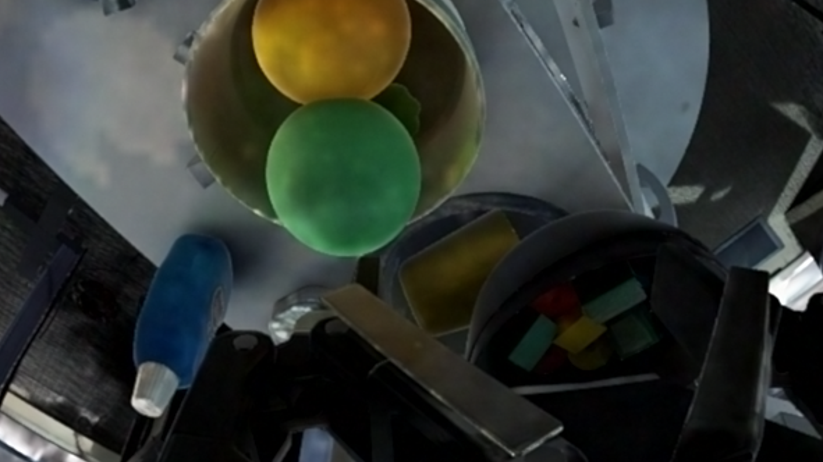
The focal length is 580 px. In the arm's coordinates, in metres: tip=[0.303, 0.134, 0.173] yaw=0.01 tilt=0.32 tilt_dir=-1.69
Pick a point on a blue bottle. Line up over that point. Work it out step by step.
Blue bottle: at (185, 304)
Spot straight below the gripper: (481, 61)
Error right in the image ≈ -0.173 m
Error up in the image ≈ -0.120 m
Image right, in the arm's axes = (cos(yaw), sin(yaw)) = (cos(0.01), sin(0.01)) = (1.000, 0.010)
Image up, in the arm's axes = (-sin(yaw), cos(yaw)) = (-0.010, 1.000)
Move = error right × image right + error up × image up = -0.173 × (1.000, 0.010) + (-0.120) × (-0.010, 1.000) = (-0.172, -0.122) m
Target = tip + move = (0.303, 0.134) + (-0.172, -0.122) = (0.131, 0.012) m
Length of the move = √((-0.172)² + (-0.122)²) = 0.211 m
Lined up already (within 0.02 m)? 0.211 ≥ 0.02, so no
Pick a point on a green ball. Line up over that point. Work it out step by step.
Green ball: at (327, 152)
Spot straight below the gripper: (481, 61)
Error right in the image ≈ -0.063 m
Error up in the image ≈ 0.015 m (measured parallel to the ground, though from here the point appears below the landing spot)
Image right, in the arm's axes = (cos(yaw), sin(yaw)) = (cos(0.01), sin(0.01)) = (1.000, 0.010)
Image up, in the arm's axes = (-sin(yaw), cos(yaw)) = (-0.010, 1.000)
Move = error right × image right + error up × image up = -0.063 × (1.000, 0.010) + 0.015 × (-0.010, 1.000) = (-0.063, 0.014) m
Target = tip + move = (0.303, 0.134) + (-0.063, 0.014) = (0.240, 0.148) m
Length of the move = √((-0.063)² + 0.014²) = 0.065 m
Lined up already (within 0.02 m)? 0.065 ≥ 0.02, so no
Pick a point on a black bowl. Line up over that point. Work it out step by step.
Black bowl: at (541, 247)
Spot straight below the gripper: (481, 61)
Error right in the image ≈ 0.031 m
Error up in the image ≈ -0.083 m
Image right, in the arm's axes = (cos(yaw), sin(yaw)) = (cos(0.01), sin(0.01)) = (1.000, 0.010)
Image up, in the arm's axes = (-sin(yaw), cos(yaw)) = (-0.010, 1.000)
Move = error right × image right + error up × image up = 0.031 × (1.000, 0.010) + (-0.083) × (-0.010, 1.000) = (0.032, -0.083) m
Target = tip + move = (0.303, 0.134) + (0.032, -0.083) = (0.335, 0.051) m
Length of the move = √(0.032² + (-0.083)²) = 0.089 m
Lined up already (within 0.02 m)? 0.089 ≥ 0.02, so no
